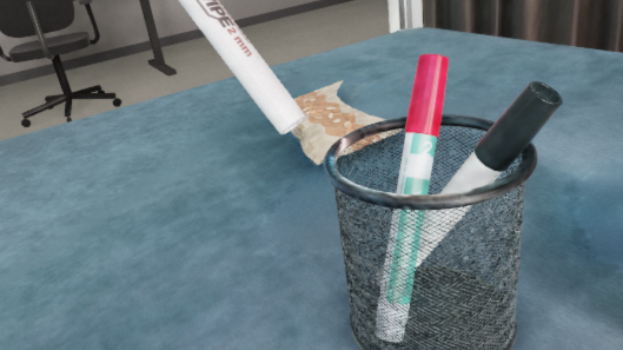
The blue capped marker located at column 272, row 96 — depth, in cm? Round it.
Approximately 23 cm.
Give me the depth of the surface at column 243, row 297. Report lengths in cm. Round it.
Around 31 cm.
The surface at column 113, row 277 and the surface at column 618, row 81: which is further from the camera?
The surface at column 618, row 81 is deeper.
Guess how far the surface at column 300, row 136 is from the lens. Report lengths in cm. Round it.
Close to 50 cm.
